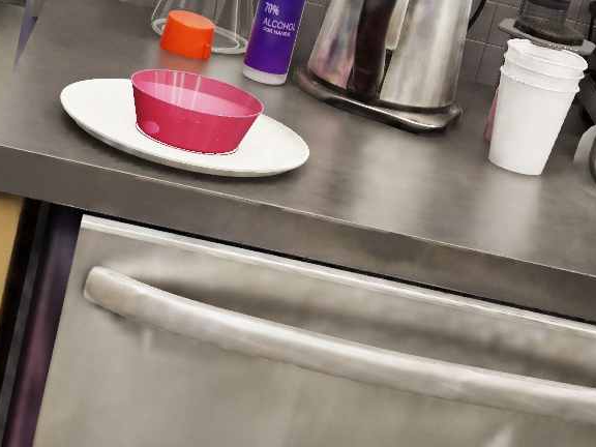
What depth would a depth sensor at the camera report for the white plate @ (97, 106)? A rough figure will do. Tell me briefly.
Around 1.7 meters.
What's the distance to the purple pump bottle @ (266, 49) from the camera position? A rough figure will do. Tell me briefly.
It's roughly 1.9 meters from the lens.
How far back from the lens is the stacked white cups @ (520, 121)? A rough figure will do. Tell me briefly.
Depth: 1.9 meters.
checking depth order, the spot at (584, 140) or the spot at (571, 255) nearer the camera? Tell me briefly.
The spot at (584, 140), by the look of it.
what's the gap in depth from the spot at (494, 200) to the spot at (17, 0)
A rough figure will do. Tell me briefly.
The spot at (17, 0) sits 0.5 meters further back.
